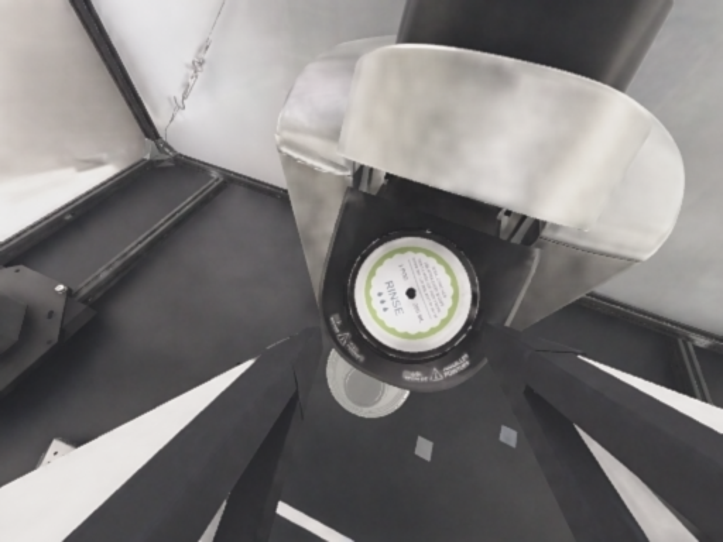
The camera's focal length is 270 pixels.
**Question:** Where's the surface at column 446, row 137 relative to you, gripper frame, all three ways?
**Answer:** 0.7 cm right; 6.9 cm up; 0.8 cm forward.

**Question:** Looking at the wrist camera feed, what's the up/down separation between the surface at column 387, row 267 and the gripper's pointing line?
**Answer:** 1.5 cm up.

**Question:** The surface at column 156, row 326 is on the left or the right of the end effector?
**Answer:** Left.

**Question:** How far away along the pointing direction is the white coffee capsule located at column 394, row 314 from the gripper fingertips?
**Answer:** ~2.7 cm.

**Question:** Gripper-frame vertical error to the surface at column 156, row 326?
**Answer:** 17.7 cm down.

